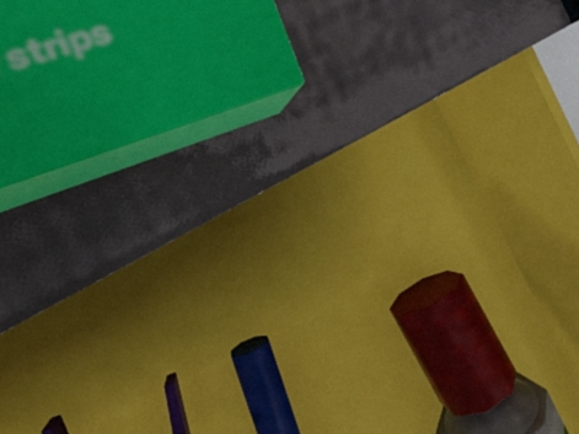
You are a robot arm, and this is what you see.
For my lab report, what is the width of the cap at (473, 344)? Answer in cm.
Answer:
roughly 2.3 cm
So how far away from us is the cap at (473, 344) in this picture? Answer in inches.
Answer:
roughly 4.7 in
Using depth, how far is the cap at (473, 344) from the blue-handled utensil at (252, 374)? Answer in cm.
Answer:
roughly 6.0 cm
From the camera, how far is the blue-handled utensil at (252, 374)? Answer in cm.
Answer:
roughly 12.1 cm
